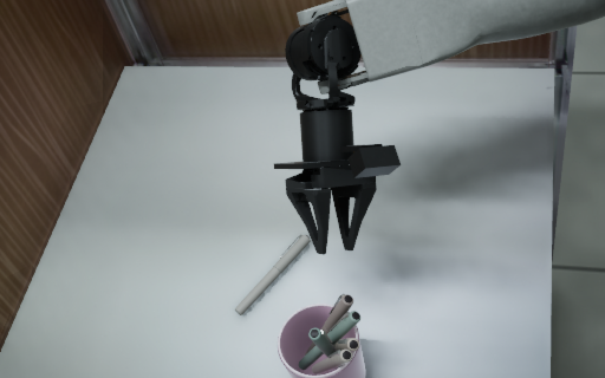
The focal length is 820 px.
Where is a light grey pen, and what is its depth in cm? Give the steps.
Location: (266, 284)
Endpoints: (237, 312), (277, 269)
Size in the image = √((277 − 237)² + (312 − 269)²) = 59 px
Actual size ≈ 7.7 cm
Distance from the camera = focal length × actual size / size in the image = 820 × 7.7 / 59 = 107.0 cm
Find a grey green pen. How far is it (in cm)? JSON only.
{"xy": [307, 360], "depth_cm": 97.4}
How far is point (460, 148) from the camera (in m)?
1.159
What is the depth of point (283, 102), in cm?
127.6
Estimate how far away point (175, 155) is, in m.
1.250
